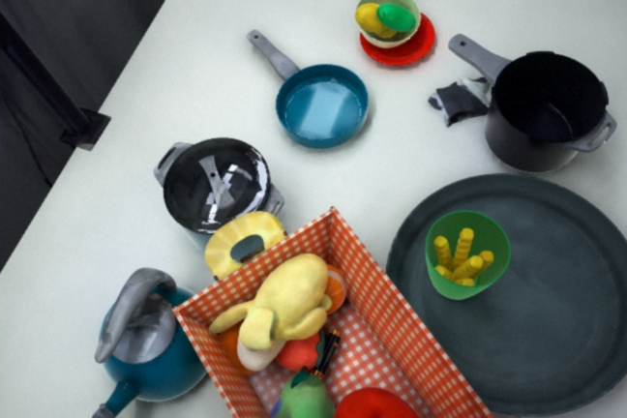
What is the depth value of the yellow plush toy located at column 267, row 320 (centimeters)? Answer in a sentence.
The camera is separated from the yellow plush toy located at column 267, row 320 by 52.3 centimetres.
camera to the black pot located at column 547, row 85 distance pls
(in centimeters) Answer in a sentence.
From the viewpoint of this photo, the black pot located at column 547, row 85 is 69.0 centimetres away.
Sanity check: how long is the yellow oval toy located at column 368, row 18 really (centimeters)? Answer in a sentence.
The estimate for the length of the yellow oval toy located at column 368, row 18 is 7.8 centimetres.
